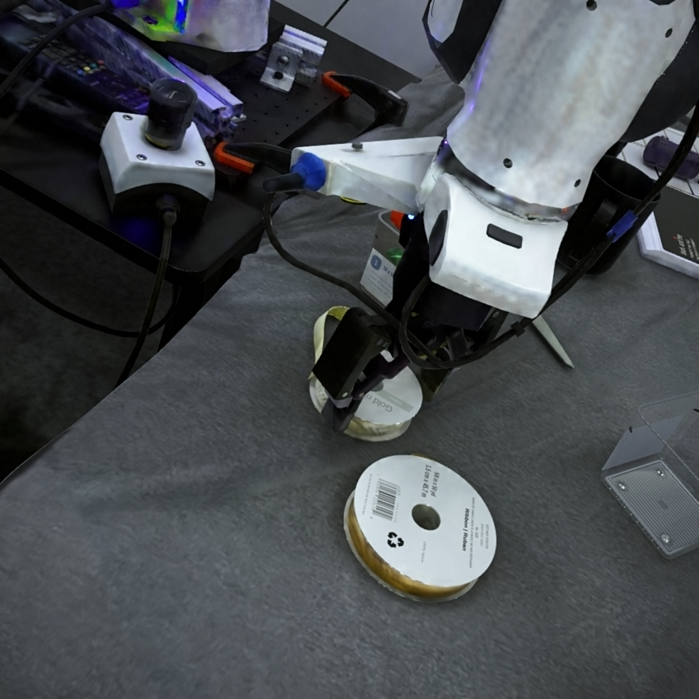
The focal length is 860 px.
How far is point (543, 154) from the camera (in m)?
0.451
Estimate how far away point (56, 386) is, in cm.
149.2
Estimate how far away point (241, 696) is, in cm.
45.1
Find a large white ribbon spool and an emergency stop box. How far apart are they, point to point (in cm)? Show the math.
Large white ribbon spool: pixel (376, 505), depth ≈ 55.0 cm
Emergency stop box: pixel (146, 153), depth ≈ 68.2 cm
Gap across the image ≈ 31.2 cm
Depth gap = 68.2 − 55.0 = 13.2 cm
Distance = √(gap across the image² + depth gap²) = √(31.2² + 13.2²) = 33.9 cm
